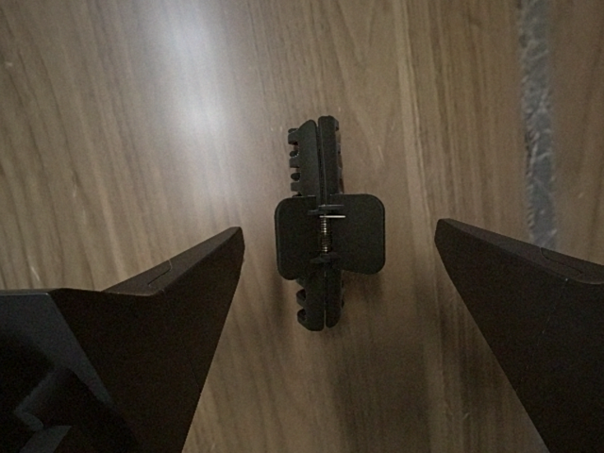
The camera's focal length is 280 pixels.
Is the black hair clip located at (346, 241) in excess of 30 cm from the lens? (Y/N)
N

How far does the camera sit from the spot at (383, 158)? Measure in centimetres. Just the number.
16.2

How distant is the black hair clip located at (346, 241) from the spot at (555, 101)? Measure in centimetres. Just the number.
16.1

How far into the scene is the spot at (239, 39), counting from the camera? Measure in centimetres. Just the number.
14.7

Depth to the spot at (404, 76), please. Measure in centimetres. Just the number.
15.7

For this image, determine the depth of the spot at (555, 101). Measure in centimetres. Just the number.
16.6

Please report the distance between the lens and the spot at (132, 178). Measure in centimetres. Just the number.
15.2

Looking at this photo, what's the depth of the spot at (360, 31)? Measure in centimetres. Just the number.
15.2

